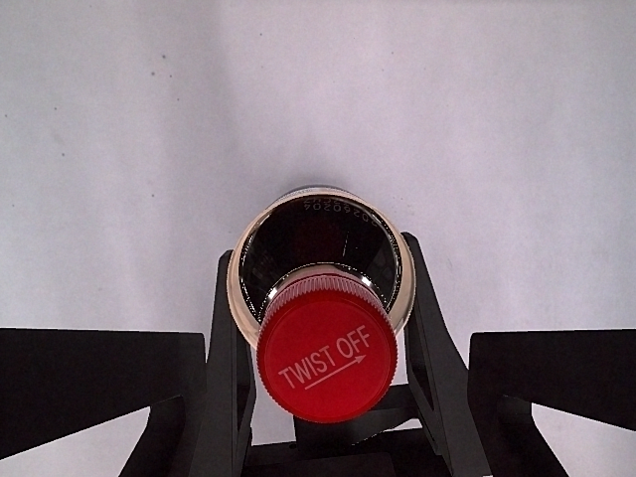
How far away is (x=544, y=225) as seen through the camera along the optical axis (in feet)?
0.837

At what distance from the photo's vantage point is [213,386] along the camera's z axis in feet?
0.494

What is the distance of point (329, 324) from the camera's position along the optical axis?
0.094m

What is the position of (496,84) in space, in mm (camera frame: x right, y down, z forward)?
(93, -80, 243)

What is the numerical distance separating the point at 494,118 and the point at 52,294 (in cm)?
25.8

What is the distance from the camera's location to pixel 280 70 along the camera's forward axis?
0.240m

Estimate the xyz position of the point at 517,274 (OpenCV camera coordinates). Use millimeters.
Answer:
(111, 20, 260)

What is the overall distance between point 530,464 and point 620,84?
243 millimetres

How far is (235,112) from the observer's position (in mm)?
243

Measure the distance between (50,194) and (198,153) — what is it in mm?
83

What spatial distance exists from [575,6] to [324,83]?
133 mm

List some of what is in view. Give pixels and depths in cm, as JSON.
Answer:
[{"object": "red bottle cap", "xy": [319, 328], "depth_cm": 9.4}]

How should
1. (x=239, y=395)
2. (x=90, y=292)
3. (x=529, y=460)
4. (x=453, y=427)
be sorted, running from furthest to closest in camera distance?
(x=90, y=292)
(x=239, y=395)
(x=453, y=427)
(x=529, y=460)

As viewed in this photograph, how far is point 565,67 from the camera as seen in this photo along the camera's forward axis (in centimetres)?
24.2

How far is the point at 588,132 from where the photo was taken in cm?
24.7

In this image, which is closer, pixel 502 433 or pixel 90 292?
pixel 502 433

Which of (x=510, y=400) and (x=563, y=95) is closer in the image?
(x=510, y=400)

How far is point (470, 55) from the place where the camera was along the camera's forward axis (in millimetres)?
240
